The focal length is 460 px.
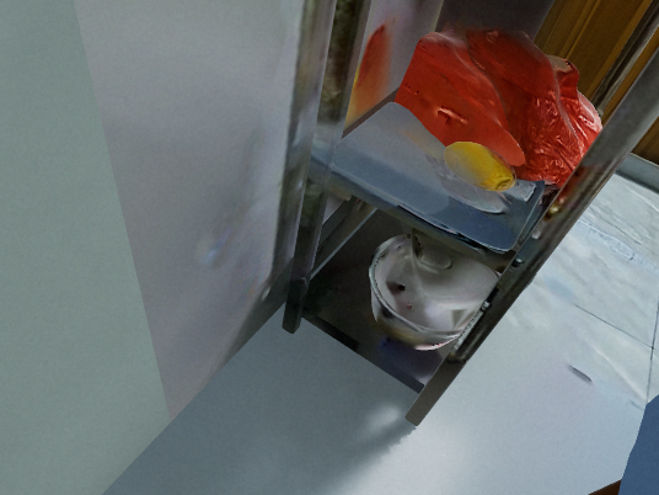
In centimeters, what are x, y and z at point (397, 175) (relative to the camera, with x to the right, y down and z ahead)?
(9.1, -9.6, 61.7)

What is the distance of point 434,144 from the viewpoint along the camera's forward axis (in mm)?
675

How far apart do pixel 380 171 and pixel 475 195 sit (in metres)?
0.129

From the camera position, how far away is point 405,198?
2.045ft

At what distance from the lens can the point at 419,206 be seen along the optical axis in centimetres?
61.6

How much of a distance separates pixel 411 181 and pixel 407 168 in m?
0.025

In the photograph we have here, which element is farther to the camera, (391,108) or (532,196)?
(391,108)

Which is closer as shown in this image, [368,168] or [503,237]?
[503,237]

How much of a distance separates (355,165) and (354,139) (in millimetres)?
42

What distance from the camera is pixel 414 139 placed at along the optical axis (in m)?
0.676

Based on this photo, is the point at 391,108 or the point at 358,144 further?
the point at 391,108

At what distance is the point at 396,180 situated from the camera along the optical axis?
0.617 metres

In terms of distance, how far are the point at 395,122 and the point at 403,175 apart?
125 mm

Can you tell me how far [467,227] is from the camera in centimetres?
59.2

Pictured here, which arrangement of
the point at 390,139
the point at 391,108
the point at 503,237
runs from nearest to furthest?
1. the point at 503,237
2. the point at 390,139
3. the point at 391,108

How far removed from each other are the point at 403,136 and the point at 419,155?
1.88 inches

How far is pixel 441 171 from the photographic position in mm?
632

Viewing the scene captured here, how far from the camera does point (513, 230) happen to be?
1.876 ft

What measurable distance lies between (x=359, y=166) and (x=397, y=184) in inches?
2.32

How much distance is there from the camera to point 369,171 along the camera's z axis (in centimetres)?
63.1

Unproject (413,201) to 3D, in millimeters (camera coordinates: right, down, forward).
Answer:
(113, -62, 617)

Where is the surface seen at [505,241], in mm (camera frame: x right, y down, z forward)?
(221, -7, 574)

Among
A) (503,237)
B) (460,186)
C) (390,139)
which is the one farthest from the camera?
(390,139)
